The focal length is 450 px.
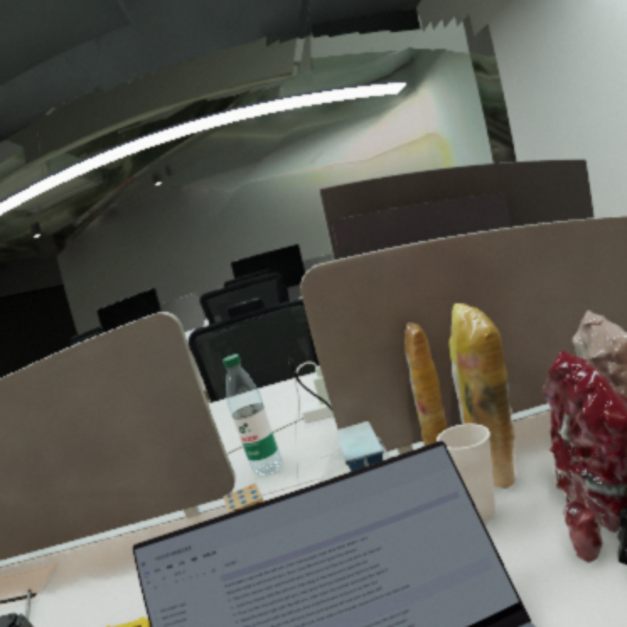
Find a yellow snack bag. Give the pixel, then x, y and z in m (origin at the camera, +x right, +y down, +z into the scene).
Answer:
(474, 403), at (0.207, 0.114, 0.551)

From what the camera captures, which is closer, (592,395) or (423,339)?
(592,395)

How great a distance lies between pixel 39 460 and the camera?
2.307 feet

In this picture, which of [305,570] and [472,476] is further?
[472,476]

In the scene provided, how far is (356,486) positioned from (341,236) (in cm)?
58.9

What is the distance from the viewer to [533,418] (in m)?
0.728

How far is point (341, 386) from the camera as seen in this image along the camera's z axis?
2.335ft

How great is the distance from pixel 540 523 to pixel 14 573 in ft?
3.183

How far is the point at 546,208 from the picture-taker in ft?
3.057

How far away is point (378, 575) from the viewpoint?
360mm

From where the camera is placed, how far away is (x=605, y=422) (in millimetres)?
378

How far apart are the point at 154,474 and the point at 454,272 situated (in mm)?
596

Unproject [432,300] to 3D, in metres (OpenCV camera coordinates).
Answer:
(0.185, -0.022, 0.699)

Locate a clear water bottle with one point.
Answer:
(248, 415)

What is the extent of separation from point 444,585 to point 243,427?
0.513 metres

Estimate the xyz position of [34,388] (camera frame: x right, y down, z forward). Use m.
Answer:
(-0.488, 0.094, 0.687)

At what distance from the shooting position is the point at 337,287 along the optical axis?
2.267 feet

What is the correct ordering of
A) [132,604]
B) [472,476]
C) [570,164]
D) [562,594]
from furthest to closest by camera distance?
[570,164], [132,604], [472,476], [562,594]

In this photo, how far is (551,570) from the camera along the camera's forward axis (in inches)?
14.64
